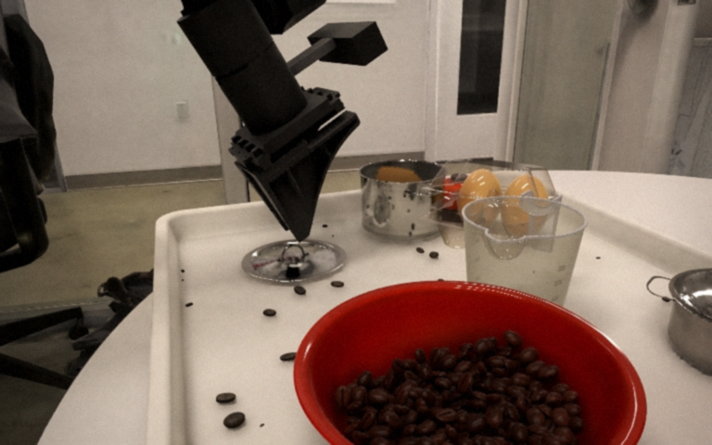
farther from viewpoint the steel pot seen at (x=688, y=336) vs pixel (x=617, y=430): the steel pot seen at (x=688, y=336)
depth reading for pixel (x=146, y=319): 41.3 cm
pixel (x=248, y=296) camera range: 43.4 cm
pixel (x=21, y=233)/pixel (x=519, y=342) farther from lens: pixel (x=21, y=233)
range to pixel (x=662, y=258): 46.4 cm
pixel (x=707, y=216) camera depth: 59.4 cm
